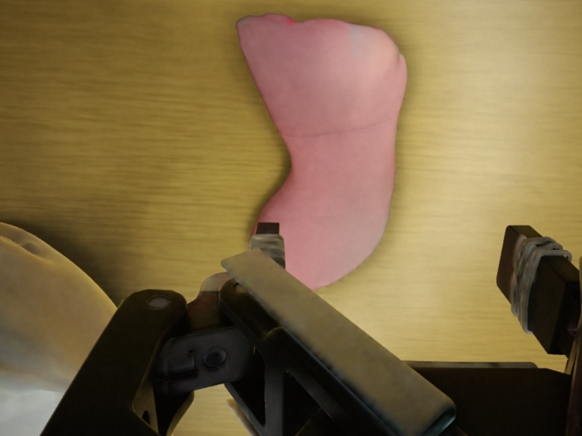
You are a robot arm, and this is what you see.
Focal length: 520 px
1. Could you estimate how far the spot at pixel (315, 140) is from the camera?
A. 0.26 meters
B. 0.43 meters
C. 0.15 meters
A.
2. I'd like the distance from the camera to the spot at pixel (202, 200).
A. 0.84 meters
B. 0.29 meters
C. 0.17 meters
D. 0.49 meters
B.
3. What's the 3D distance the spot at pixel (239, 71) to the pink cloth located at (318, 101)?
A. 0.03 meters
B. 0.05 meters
B.
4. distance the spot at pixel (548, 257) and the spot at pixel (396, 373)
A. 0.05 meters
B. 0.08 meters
B.
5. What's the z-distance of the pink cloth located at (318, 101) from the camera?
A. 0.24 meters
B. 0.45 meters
A.
